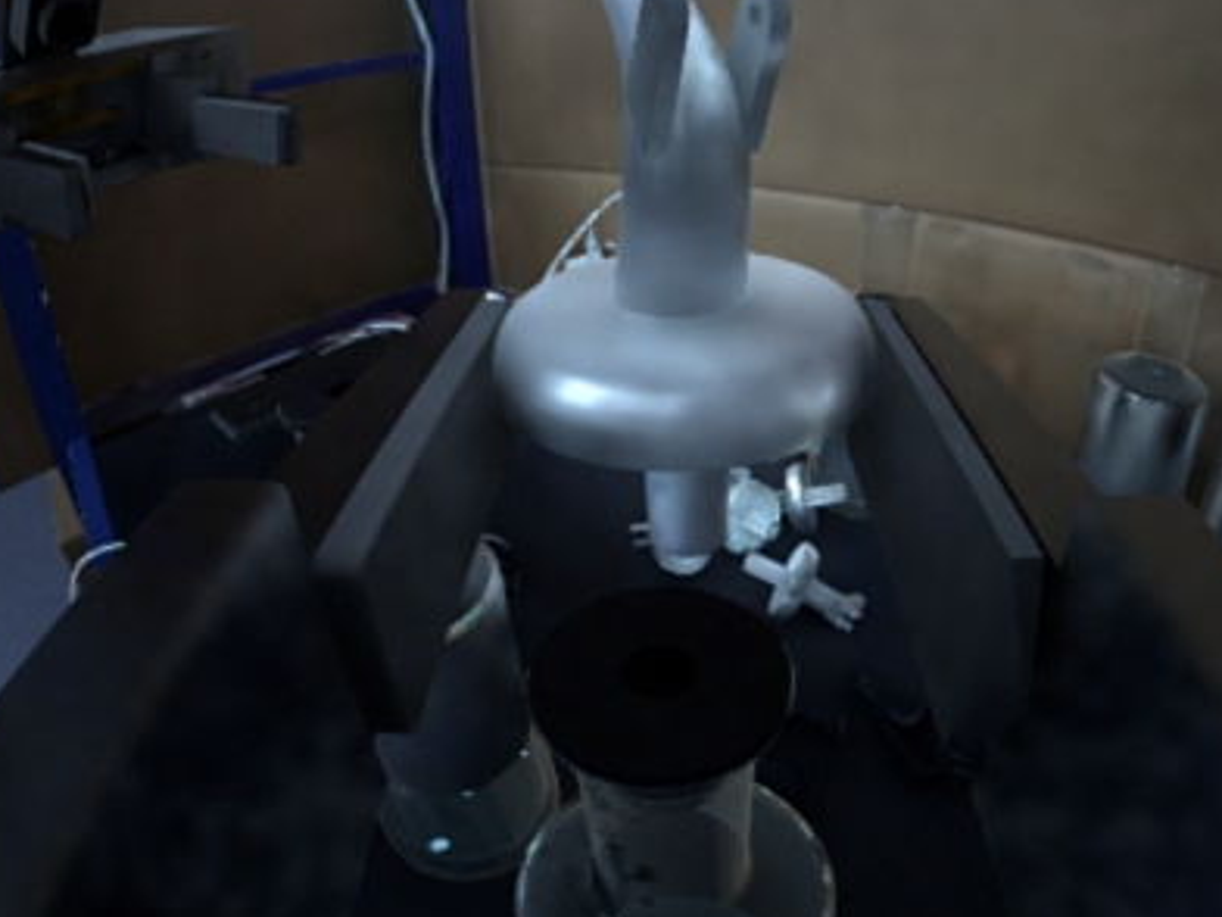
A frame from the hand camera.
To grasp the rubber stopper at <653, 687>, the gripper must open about 3.3 centimetres.
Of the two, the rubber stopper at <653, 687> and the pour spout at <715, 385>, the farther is the rubber stopper.
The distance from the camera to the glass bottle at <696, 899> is 10.3 centimetres.
